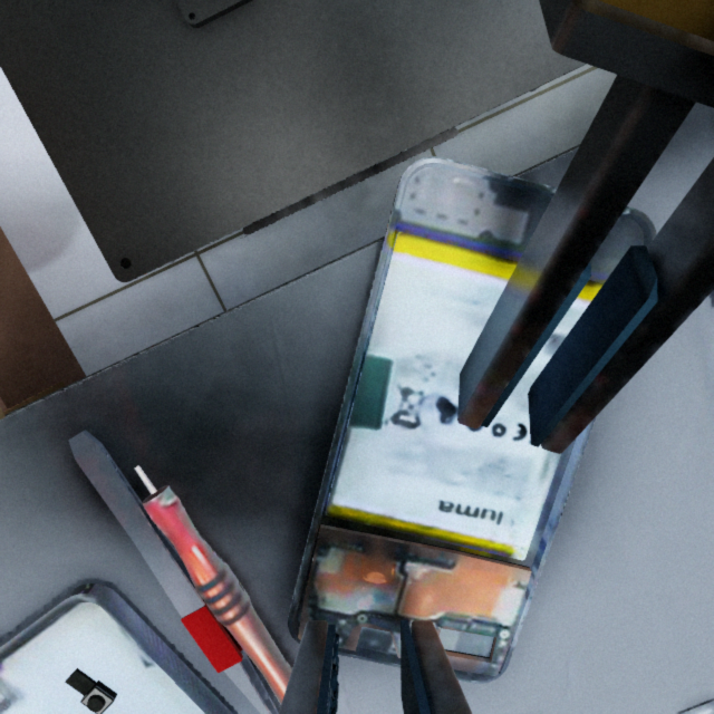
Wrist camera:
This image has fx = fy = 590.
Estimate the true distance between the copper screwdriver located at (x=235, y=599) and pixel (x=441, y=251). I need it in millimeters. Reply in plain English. 122 mm
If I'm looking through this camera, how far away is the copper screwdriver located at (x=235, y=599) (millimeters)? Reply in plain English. 183 mm.
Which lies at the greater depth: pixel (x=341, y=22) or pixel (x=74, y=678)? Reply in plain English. It's pixel (x=341, y=22).
